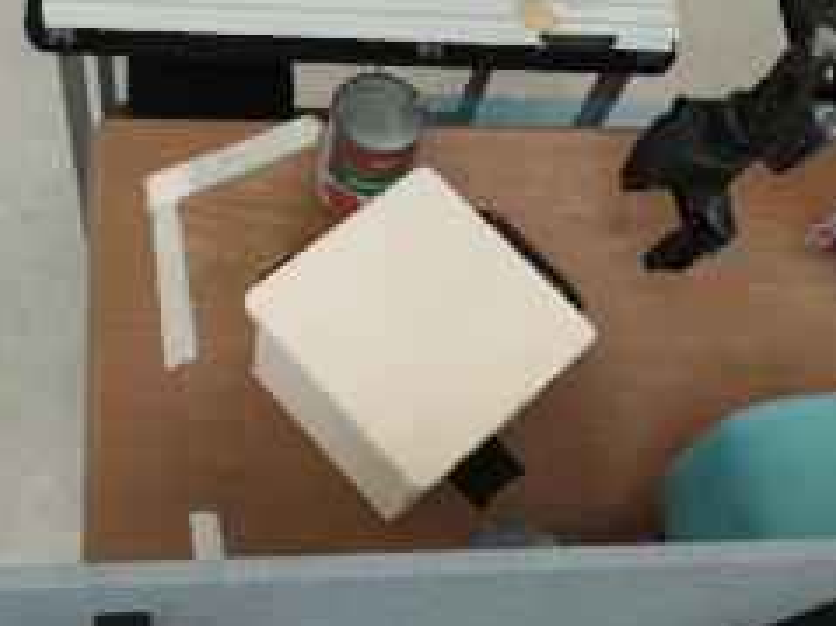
Set the gripper width for the cream box at pixel (x=407, y=375): how wide is it in centimeters?
Answer:
16.7 cm.
I'd like the distance from the camera to the cream box at pixel (x=407, y=375). [centimeters]
Answer:
57.9 cm.
